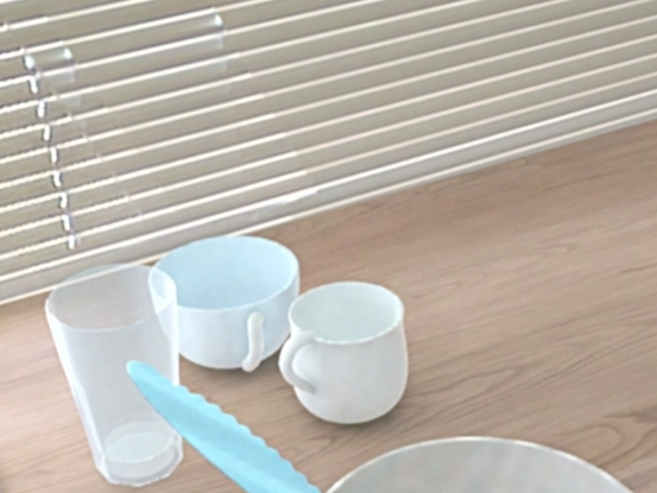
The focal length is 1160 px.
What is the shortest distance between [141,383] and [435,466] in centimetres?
18.2

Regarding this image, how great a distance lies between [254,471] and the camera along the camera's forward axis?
62.4 centimetres

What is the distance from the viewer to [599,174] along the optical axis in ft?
3.838

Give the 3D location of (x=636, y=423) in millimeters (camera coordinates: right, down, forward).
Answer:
(219, 126, 818)

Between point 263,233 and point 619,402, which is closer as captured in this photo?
point 619,402

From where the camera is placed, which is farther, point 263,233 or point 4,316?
point 263,233

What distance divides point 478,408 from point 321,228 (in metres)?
0.312

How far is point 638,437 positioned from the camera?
0.804m

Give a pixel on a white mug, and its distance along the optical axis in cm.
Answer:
[355, 362], 79.6 cm

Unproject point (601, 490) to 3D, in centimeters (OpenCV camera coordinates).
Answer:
(15.4, 13.8, 64.8)

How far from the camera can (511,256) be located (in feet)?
3.397

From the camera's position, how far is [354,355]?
794 millimetres

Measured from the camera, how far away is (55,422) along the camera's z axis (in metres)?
0.856

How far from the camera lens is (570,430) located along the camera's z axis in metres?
0.815

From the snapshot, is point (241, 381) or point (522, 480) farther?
point (241, 381)

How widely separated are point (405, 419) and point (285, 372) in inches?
4.21

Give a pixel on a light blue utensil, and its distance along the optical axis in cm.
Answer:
(270, 490), 61.9 cm

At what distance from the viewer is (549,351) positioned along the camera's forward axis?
2.962 ft

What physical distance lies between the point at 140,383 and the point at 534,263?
0.487 m
